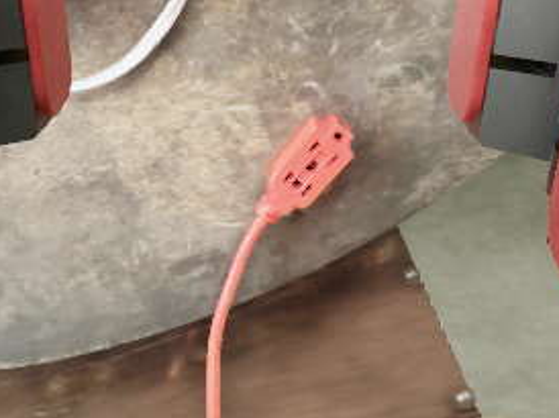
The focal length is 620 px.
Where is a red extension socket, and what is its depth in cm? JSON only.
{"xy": [296, 170], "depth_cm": 32.5}
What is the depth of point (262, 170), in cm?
34.9
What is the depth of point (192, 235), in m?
0.365
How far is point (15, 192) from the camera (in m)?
0.352
